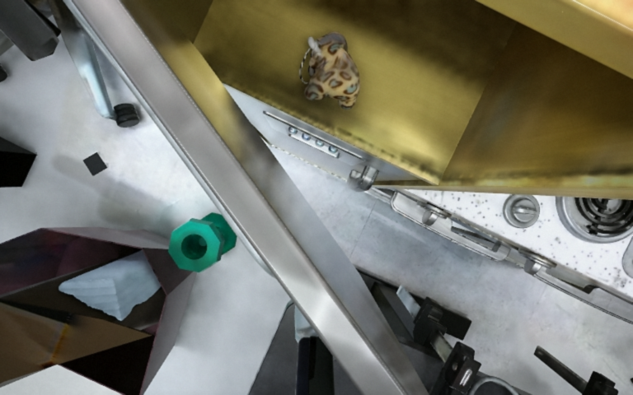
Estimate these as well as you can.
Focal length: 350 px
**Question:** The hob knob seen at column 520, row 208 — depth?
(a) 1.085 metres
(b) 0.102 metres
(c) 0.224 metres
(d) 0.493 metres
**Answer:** (d)

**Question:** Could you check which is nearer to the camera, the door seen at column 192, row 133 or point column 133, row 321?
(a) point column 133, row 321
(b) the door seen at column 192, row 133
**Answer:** (b)

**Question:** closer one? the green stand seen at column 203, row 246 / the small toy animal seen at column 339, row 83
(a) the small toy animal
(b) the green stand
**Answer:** (a)

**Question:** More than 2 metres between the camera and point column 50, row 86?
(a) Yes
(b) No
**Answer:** (b)

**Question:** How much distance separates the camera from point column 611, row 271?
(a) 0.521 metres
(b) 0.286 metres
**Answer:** (a)

